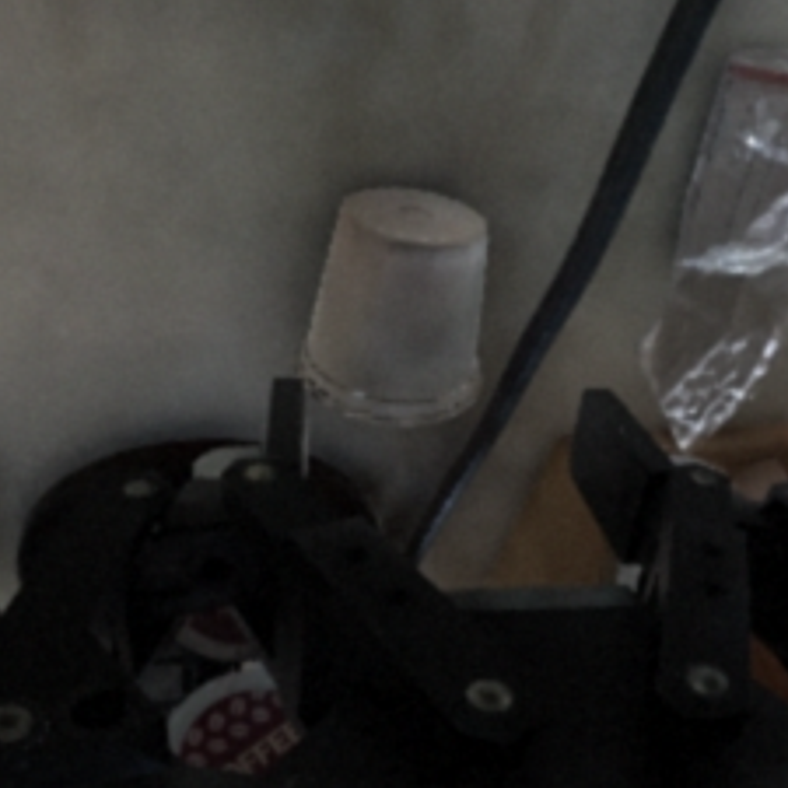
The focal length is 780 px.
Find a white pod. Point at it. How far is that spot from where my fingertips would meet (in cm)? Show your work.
Where the fingertips would meet: pixel (437, 415), depth ≈ 17.2 cm
White pod: pixel (411, 369), depth ≈ 18.2 cm
Forward = object depth − fingertip depth = 18.2 − 17.2 = 1.0 cm
Right of the fingertips ≈ -0.4 cm
Down from the fingertips ≈ -1.1 cm
Straight-line distance = √(forward² + right² + down²) = √(1.0² + (-0.4)² + (-1.1)²) = 1.5 cm
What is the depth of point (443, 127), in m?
0.182
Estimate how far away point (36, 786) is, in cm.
7.2
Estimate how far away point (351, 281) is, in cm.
17.6
